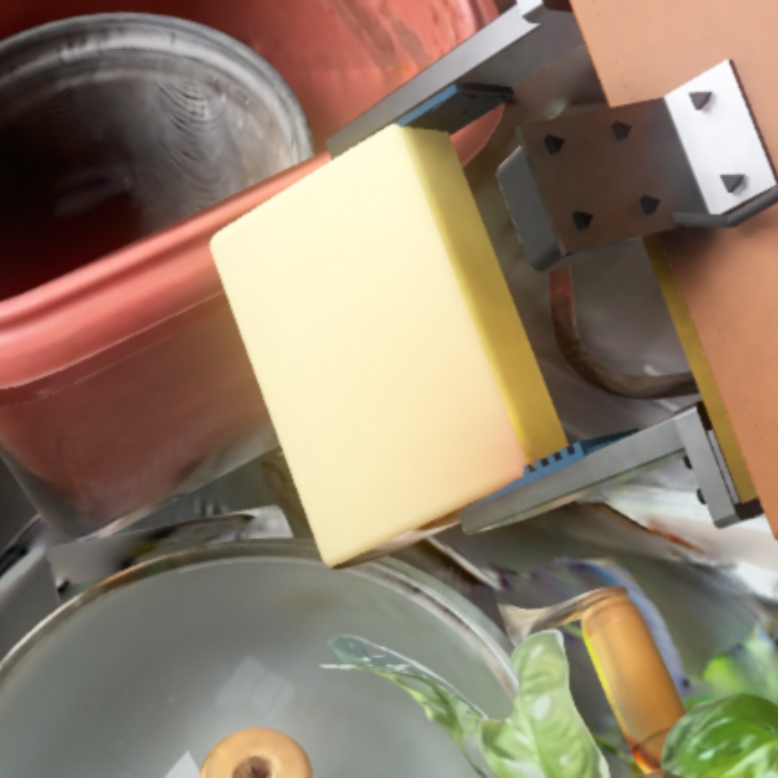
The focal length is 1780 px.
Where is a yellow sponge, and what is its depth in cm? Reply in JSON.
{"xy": [337, 276], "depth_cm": 43.2}
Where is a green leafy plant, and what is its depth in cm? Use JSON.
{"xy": [542, 735], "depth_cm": 58.1}
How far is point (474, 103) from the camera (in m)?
0.42
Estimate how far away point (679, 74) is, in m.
0.36
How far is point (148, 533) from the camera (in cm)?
75.5
